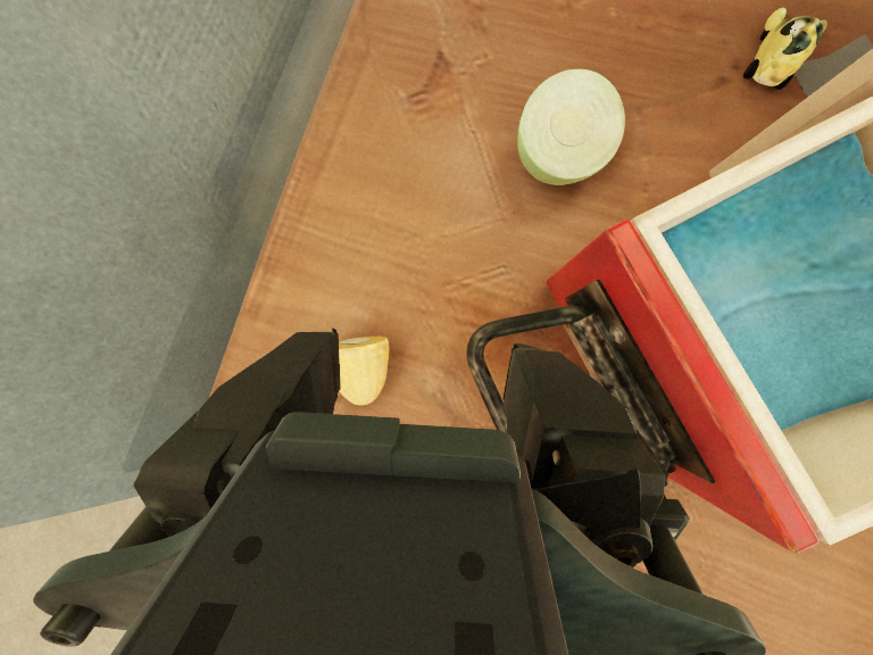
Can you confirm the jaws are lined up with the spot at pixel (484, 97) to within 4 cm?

No

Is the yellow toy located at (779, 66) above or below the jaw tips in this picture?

Above

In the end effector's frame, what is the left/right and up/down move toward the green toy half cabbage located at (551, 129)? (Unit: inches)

Right by 2.4 in, up by 2.6 in

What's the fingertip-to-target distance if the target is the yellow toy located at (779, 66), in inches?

9.8 in

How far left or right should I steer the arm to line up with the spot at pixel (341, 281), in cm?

Left by 5.3 cm

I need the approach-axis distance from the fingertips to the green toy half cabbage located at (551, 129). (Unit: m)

0.109 m

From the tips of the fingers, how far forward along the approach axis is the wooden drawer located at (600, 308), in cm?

3.9 cm

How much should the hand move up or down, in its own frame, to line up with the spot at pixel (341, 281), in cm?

Down by 1.5 cm

